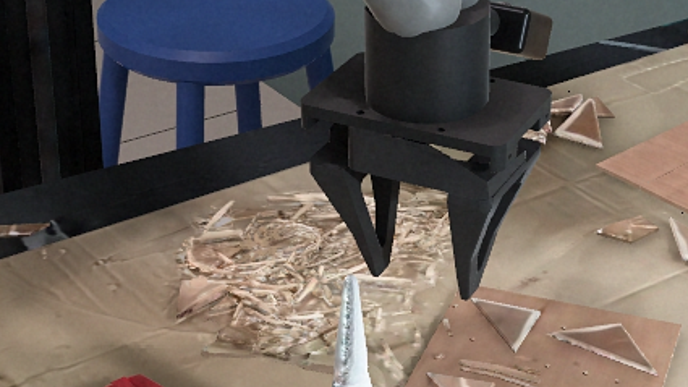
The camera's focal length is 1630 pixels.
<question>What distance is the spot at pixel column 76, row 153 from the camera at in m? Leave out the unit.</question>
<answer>1.277</answer>
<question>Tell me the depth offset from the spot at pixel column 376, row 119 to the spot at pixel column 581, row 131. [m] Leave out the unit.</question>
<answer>0.336</answer>
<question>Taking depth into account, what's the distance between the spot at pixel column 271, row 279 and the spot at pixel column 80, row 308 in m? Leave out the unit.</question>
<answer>0.106</answer>
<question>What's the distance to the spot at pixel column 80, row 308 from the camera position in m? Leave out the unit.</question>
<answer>0.886</answer>
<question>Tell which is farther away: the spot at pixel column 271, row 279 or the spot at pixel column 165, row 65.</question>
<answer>spot at pixel column 165, row 65</answer>
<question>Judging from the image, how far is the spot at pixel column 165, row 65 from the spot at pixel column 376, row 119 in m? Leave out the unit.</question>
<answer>1.253</answer>
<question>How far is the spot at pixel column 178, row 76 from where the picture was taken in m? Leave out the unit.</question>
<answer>1.960</answer>
